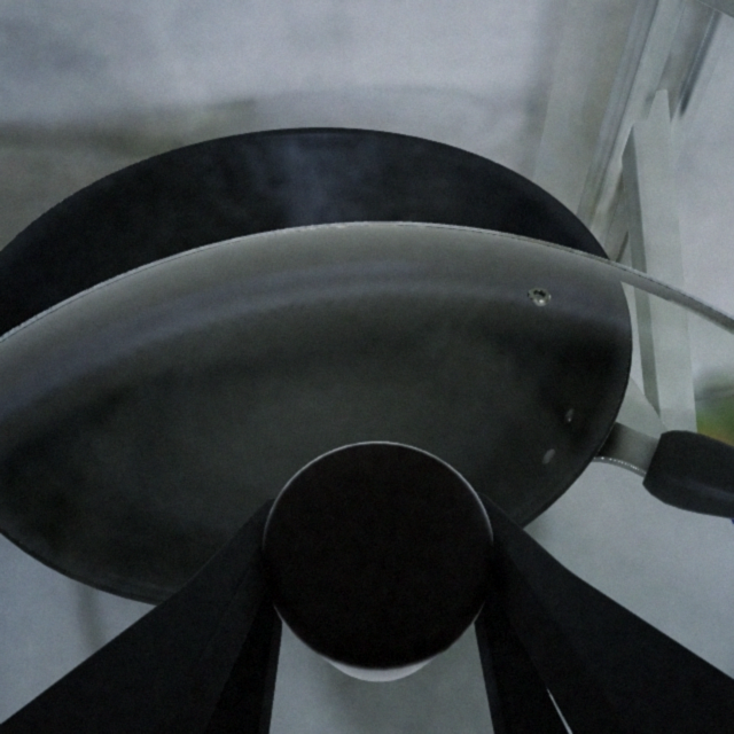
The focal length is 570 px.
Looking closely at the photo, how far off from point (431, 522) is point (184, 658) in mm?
42

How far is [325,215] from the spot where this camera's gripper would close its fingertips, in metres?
0.329

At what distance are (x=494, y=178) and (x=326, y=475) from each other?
30.8 cm

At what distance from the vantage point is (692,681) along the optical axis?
0.056 metres

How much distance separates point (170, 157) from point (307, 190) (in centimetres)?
9.4

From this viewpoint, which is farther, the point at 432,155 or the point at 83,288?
the point at 432,155

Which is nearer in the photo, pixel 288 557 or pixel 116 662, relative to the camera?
pixel 116 662

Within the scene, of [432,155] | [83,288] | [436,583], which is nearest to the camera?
[436,583]

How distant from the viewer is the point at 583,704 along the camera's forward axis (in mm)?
59

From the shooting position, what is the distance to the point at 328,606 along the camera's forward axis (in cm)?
8.2

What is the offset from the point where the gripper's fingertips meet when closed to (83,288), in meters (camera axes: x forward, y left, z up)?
(0.228, 0.172, 0.078)

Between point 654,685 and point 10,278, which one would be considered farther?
point 10,278

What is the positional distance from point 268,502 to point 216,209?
1.085ft

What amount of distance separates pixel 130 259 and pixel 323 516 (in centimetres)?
32.7

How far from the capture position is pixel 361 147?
39.4 centimetres

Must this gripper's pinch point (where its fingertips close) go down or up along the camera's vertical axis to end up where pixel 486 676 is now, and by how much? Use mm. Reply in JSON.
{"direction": "down", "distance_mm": 23}

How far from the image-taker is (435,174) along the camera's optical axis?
38.2 cm

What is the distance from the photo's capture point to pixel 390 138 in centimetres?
38.7

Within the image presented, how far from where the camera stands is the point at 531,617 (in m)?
0.074

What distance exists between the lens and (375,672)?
0.270 ft

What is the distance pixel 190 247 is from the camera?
39.2 centimetres

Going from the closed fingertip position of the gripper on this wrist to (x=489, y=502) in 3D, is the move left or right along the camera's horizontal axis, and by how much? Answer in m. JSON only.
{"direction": "right", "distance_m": 0.021}

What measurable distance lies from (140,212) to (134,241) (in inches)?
0.76

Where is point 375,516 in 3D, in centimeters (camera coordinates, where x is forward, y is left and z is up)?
(9.0, -0.1, -2.4)

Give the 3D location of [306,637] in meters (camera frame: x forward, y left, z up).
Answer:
(0.080, 0.008, -0.038)

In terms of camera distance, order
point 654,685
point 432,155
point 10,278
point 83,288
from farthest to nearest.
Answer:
point 432,155, point 83,288, point 10,278, point 654,685

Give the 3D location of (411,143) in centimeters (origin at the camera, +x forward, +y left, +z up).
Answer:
(38.3, -3.0, 15.0)
